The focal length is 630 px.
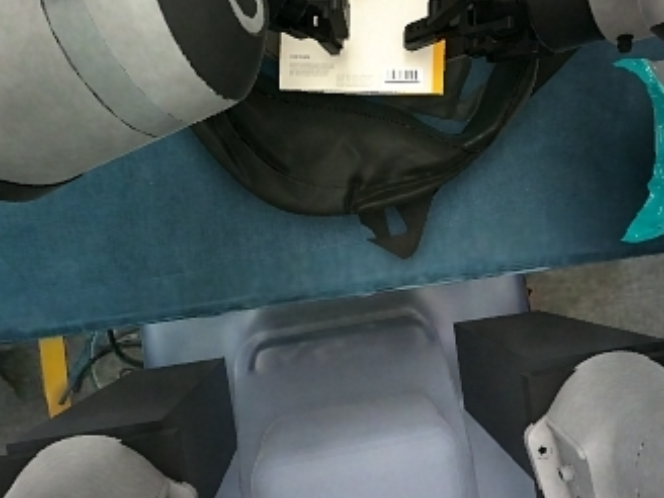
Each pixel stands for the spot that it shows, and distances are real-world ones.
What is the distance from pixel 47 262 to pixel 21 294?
0.123 ft

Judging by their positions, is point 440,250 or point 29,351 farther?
point 29,351

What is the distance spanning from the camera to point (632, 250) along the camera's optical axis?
23.61 inches

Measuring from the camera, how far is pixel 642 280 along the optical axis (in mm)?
1371

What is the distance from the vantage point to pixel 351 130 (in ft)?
1.873

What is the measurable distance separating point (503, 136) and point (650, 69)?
5.43 inches

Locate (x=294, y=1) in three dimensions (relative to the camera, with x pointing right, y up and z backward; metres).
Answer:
(-0.025, 0.175, -0.463)

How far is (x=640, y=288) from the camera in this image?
1370mm

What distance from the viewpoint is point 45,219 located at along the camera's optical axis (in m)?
0.592

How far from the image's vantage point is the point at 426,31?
531mm

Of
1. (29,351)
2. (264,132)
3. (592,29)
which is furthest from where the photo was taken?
(29,351)

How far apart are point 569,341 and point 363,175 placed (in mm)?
309

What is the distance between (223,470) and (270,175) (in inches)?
17.96

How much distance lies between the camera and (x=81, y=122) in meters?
0.299

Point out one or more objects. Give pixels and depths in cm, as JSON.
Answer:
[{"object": "black backpack", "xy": [371, 167], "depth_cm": 56.4}]

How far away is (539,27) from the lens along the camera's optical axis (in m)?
0.458

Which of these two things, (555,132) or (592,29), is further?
(555,132)

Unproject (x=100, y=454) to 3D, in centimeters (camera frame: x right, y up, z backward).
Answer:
(-19.8, -17.7, -54.7)
